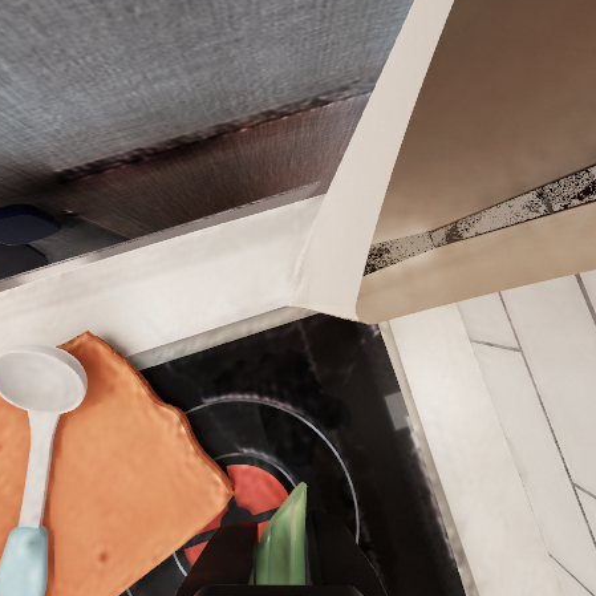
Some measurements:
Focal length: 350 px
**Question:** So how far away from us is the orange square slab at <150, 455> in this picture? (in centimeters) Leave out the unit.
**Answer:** 15.8

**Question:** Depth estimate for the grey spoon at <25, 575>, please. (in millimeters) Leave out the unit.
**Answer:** 149

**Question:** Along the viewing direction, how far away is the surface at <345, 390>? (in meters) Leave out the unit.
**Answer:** 0.170

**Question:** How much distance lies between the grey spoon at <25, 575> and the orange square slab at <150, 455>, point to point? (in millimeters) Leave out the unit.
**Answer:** 62

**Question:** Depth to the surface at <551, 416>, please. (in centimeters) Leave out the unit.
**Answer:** 14.0

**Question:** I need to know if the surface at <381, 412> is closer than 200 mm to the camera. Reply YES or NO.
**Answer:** YES

